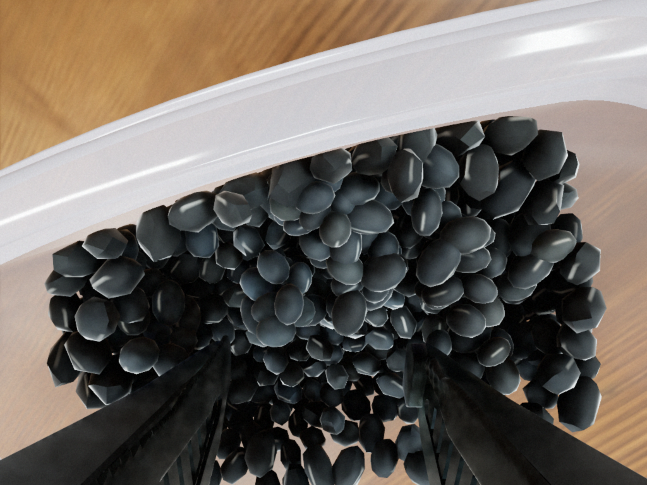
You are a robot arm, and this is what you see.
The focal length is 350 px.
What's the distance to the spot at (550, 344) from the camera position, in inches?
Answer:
~3.6 in
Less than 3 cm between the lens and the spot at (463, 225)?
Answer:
no
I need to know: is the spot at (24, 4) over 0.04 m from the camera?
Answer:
yes
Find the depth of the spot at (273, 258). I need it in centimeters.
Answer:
~8.9 cm
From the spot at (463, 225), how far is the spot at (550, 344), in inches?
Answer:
~1.8 in
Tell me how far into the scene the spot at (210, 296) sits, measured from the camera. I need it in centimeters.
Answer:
~10.8 cm
